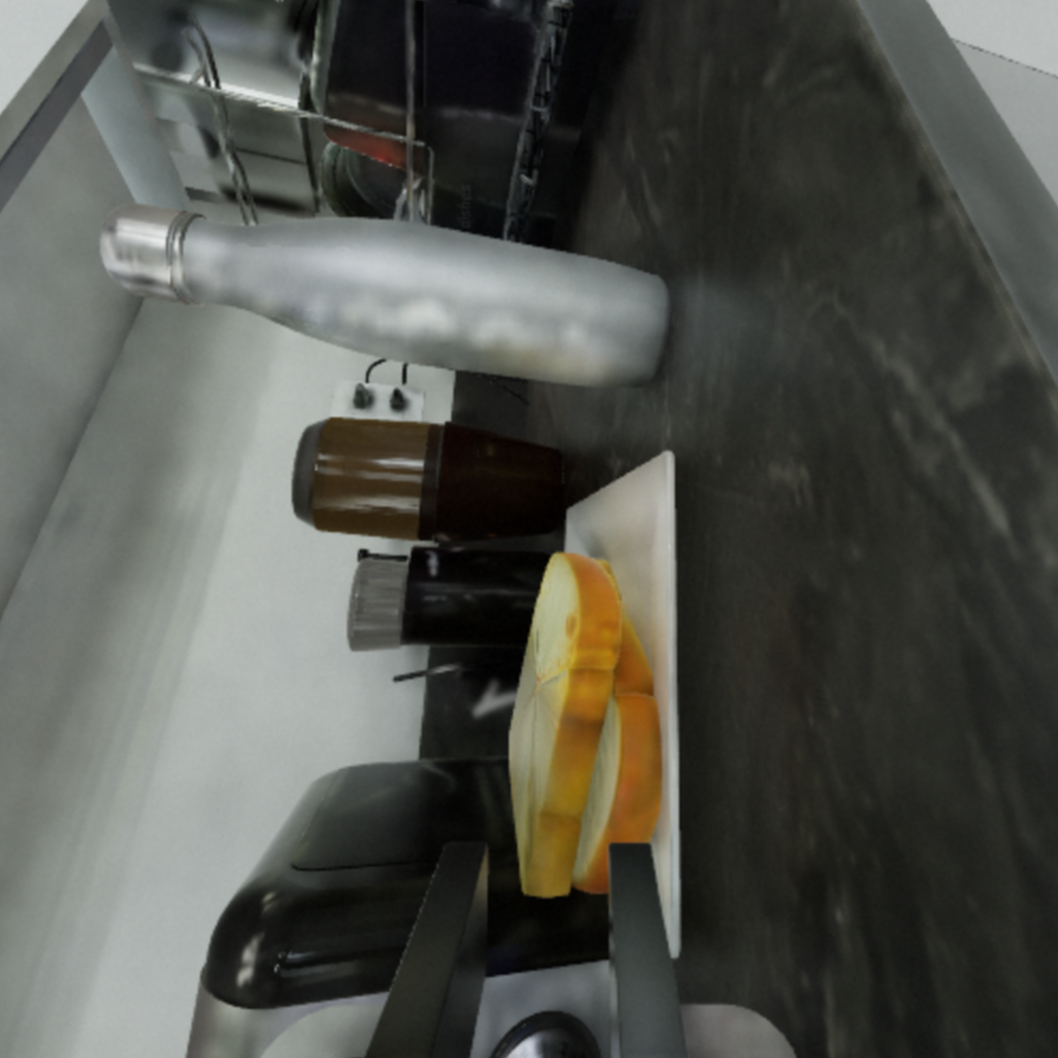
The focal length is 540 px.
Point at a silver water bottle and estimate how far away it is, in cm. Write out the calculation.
Location: (505, 290)
Opposite edges: (100, 236), (666, 339)
Span in pixels = sqrt((666 - 100)**2 + (339 - 236)**2) = 575 px
Real span ~ 25.7 cm
Distance = focal length * real span / span in pixels = 540 * 25.7 / 575 = 24.1 cm
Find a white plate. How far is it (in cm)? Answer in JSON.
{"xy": [639, 522], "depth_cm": 27.1}
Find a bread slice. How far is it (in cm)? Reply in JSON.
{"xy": [552, 665], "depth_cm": 25.8}
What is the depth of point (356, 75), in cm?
44.8
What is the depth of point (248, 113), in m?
0.688
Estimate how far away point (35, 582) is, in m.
0.545
